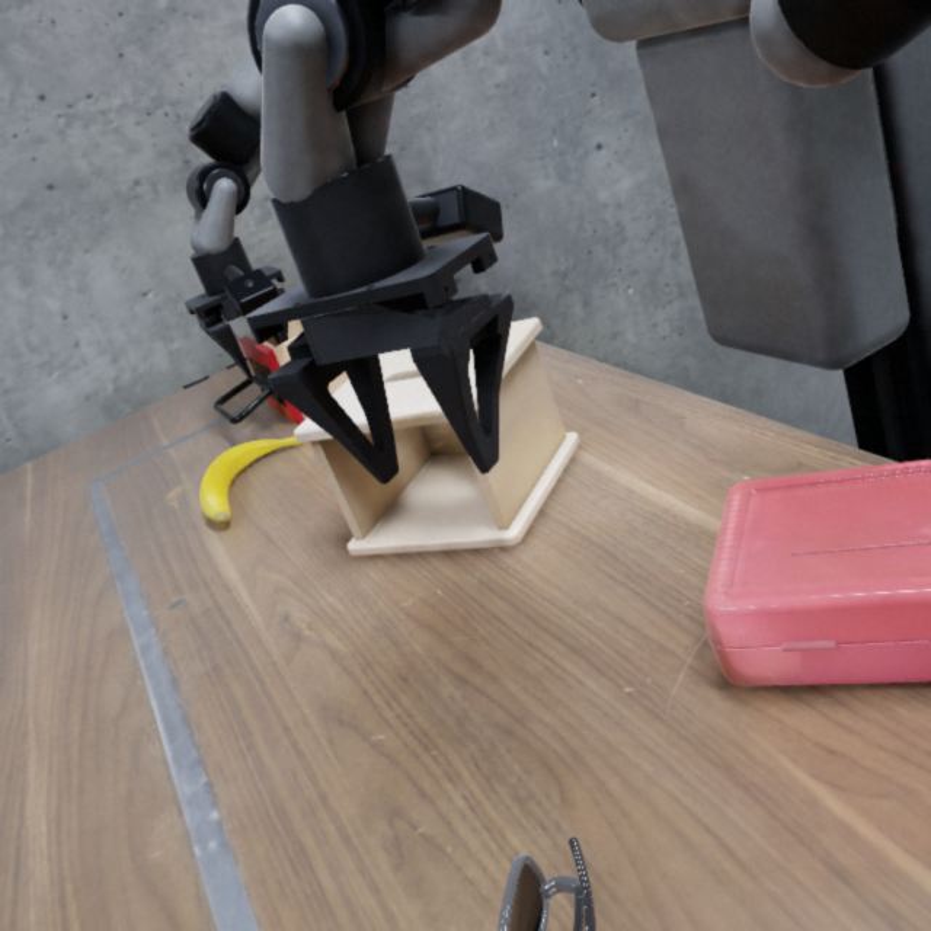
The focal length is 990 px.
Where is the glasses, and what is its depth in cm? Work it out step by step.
Position in the image: (528, 914)
Edges: (506, 883), (590, 883)
Size in the image = 590 − 506 = 84 px
Physical size ≈ 3.4 cm
Depth = focal length × physical size ÷ size in the image = 990 × 3.4 ÷ 84 = 40.1 cm
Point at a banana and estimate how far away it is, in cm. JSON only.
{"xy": [216, 486], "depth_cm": 93.4}
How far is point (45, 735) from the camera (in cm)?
68.6
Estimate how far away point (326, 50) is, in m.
0.37
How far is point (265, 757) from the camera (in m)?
0.58
